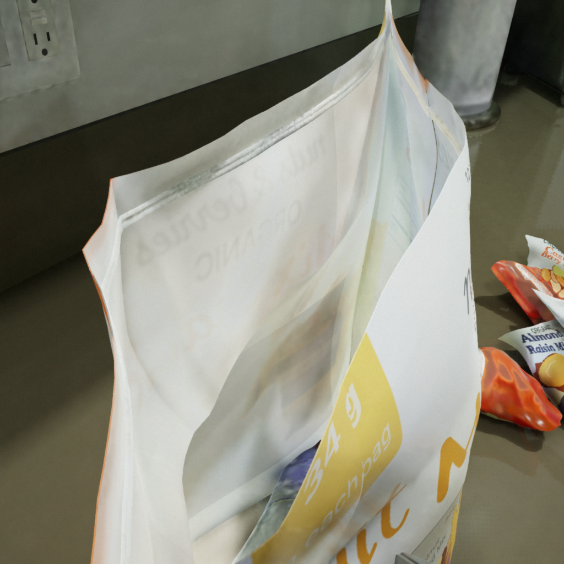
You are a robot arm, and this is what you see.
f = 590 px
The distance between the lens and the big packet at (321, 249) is 23.3 cm.
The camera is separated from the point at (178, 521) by 17.8 cm.
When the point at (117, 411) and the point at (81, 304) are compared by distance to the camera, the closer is the point at (117, 411).
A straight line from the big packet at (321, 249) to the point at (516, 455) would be 24.4 cm long.
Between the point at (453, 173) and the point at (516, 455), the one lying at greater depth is the point at (516, 455).
